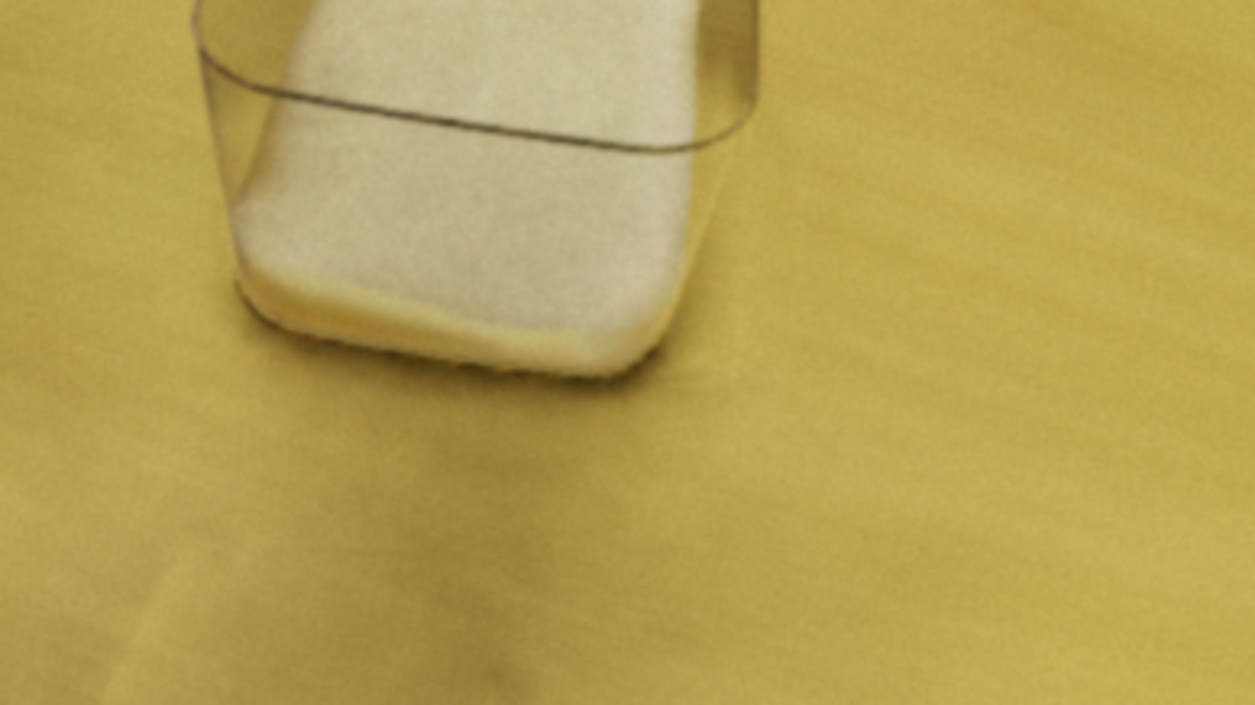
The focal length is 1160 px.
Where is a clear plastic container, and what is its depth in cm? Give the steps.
Position in the image: (545, 299)
Endpoints: (191, 22), (749, 115)
Apparent span = sqrt((749 - 191)^2 + (115 - 22)^2) = 566 px
Physical span ≈ 17.3 cm
Distance = focal length * physical span / apparent span = 1160 * 17.3 / 566 = 35.5 cm
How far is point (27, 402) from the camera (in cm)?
33.8
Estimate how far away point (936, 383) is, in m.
0.419
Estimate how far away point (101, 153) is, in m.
0.411
